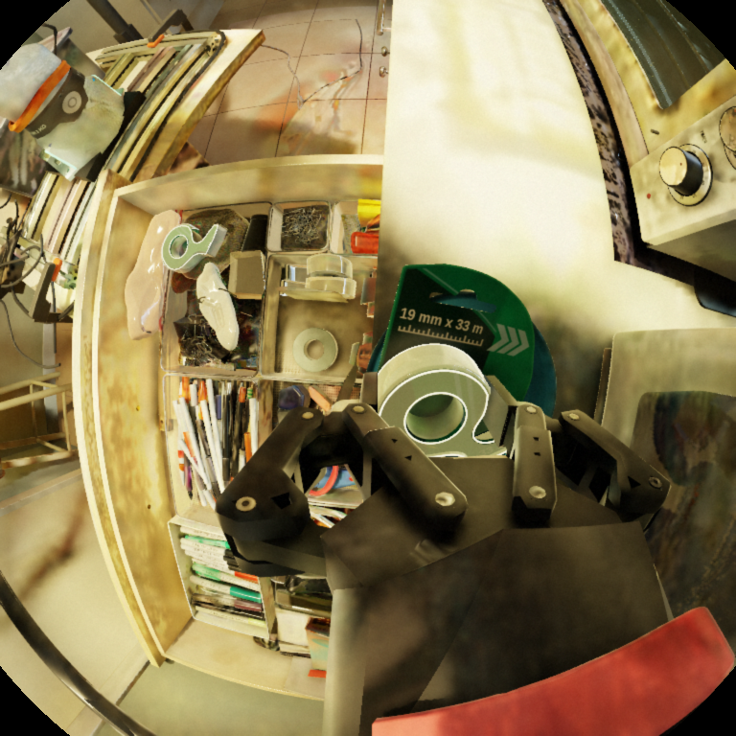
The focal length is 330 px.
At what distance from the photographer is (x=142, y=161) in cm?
36.4

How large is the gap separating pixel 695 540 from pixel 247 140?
1.636 m

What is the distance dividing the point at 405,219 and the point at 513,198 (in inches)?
3.45

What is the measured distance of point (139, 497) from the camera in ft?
1.243

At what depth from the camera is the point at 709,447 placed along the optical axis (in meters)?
0.087

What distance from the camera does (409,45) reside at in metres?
0.201

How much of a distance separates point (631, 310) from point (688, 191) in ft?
0.389

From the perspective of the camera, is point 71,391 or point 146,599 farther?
point 71,391

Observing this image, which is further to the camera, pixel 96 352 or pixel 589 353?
pixel 96 352

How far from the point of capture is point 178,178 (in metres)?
0.287

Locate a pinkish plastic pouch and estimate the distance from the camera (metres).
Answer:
[152,282], 0.361 metres

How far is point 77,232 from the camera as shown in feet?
1.120

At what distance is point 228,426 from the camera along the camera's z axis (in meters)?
0.402

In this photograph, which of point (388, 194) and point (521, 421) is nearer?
point (521, 421)

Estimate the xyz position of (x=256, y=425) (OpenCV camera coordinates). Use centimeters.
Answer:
(-14.1, 7.3, 39.3)

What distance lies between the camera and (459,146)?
0.684ft

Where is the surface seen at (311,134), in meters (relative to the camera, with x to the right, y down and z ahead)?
(-0.233, -0.970, 1.103)

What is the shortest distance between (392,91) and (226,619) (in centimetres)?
77.7
